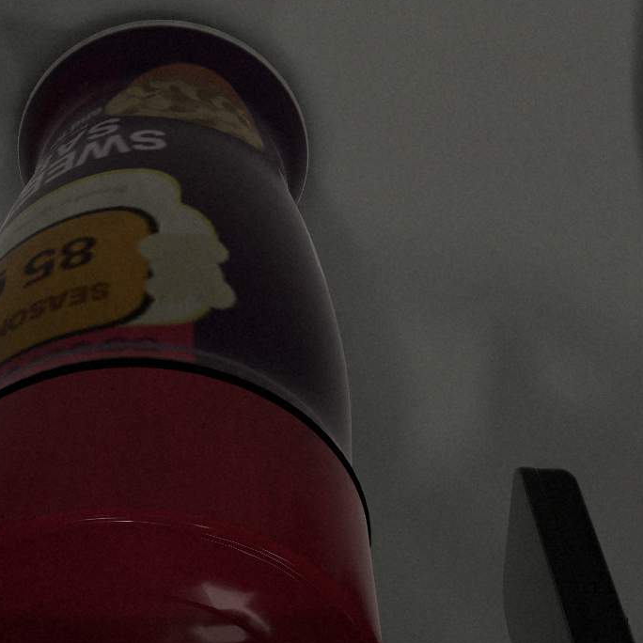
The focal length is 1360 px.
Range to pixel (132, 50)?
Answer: About 209 millimetres
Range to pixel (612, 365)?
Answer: About 263 millimetres
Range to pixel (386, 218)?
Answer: About 242 millimetres
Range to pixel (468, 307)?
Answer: About 253 millimetres
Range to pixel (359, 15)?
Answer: About 220 millimetres
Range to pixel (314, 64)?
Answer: About 224 millimetres
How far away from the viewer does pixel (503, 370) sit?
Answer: About 262 millimetres
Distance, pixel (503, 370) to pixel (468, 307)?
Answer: About 16 millimetres
